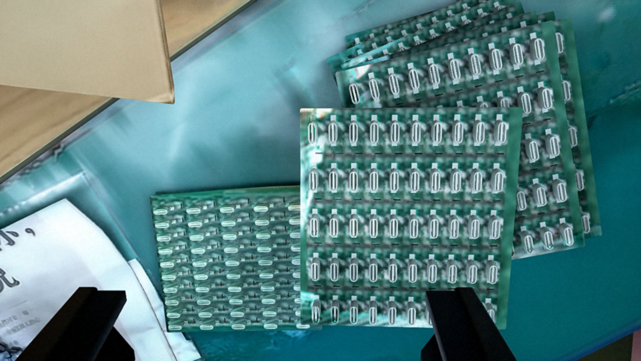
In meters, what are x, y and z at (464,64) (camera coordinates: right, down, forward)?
(0.054, -0.043, 0.215)

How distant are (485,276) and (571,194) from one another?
0.151 ft

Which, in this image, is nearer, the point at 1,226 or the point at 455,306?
the point at 455,306

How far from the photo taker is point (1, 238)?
310 mm

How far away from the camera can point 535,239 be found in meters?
0.230

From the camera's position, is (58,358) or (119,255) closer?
(58,358)

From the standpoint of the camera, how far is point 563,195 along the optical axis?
0.222 m

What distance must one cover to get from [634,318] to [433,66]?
0.202m

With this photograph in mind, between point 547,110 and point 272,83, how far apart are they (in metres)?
0.138

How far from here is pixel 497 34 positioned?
212mm

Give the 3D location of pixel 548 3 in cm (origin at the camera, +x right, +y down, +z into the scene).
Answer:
(10.9, -8.5, 27.7)

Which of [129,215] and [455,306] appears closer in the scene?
[455,306]

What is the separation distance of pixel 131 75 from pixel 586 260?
260 millimetres

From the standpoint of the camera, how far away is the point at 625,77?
0.283m

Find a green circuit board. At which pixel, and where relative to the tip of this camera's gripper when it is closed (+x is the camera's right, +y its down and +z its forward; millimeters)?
[271, 293], offset (-16, 30, 157)

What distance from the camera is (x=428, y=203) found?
22.0 cm

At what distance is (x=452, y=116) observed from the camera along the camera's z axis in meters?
0.211

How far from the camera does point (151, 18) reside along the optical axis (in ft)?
0.413
